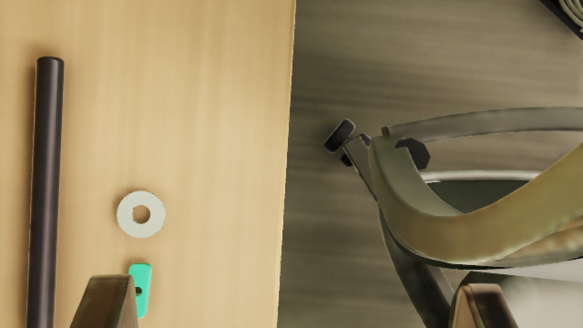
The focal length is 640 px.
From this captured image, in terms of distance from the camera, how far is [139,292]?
0.27m

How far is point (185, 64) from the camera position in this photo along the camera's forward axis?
0.890 feet

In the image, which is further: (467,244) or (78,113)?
(78,113)

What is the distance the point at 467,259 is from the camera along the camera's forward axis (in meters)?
0.24

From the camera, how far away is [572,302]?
1.389 ft

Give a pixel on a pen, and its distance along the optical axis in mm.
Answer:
[46, 266], 261 mm

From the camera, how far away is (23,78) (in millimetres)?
270

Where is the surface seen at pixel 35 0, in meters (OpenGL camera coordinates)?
(-0.108, 0.069, -0.270)

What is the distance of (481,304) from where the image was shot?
0.10 meters

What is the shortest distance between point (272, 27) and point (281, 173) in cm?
6.2

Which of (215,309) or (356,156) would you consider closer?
(215,309)

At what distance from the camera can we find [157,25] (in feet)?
0.89

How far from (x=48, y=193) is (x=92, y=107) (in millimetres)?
40

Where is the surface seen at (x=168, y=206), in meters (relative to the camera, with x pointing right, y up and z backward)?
(-0.052, -0.018, -0.272)

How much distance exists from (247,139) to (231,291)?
6.5 centimetres

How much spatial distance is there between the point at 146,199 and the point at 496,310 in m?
0.19

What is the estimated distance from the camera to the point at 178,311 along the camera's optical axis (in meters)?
0.27

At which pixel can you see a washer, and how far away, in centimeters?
(158, 209), 26.9 centimeters
